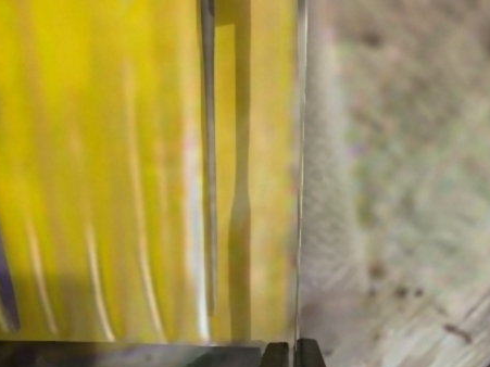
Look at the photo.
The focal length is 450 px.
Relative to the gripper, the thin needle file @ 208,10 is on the left.
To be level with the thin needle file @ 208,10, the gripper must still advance 0.035 metres.
